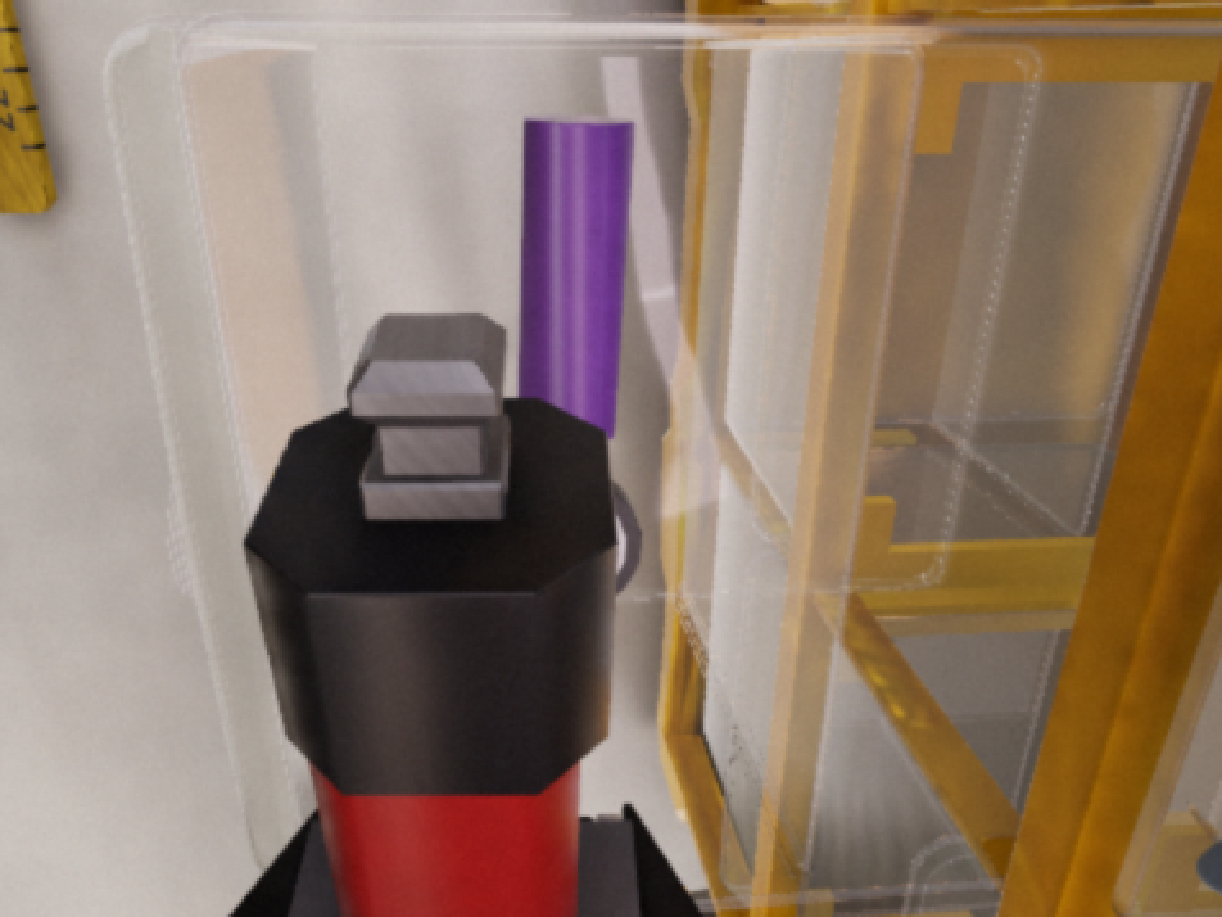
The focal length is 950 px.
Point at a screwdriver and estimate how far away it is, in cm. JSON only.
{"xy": [499, 633], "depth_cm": 5.5}
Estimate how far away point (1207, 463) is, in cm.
9.9
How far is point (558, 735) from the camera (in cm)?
6.2
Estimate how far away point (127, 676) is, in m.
0.35
